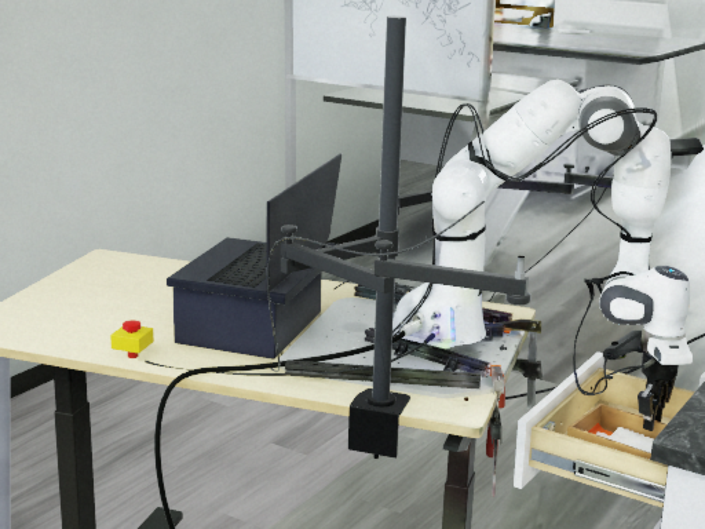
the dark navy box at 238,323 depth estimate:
2.35 metres.
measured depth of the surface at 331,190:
2.61 metres.
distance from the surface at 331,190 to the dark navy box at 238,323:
0.44 metres.
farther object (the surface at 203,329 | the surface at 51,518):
The surface at 51,518.
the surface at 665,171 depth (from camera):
2.16 metres.
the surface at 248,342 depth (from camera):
2.36 metres.
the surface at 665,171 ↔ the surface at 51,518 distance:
2.19 metres.
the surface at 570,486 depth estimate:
3.60 metres.
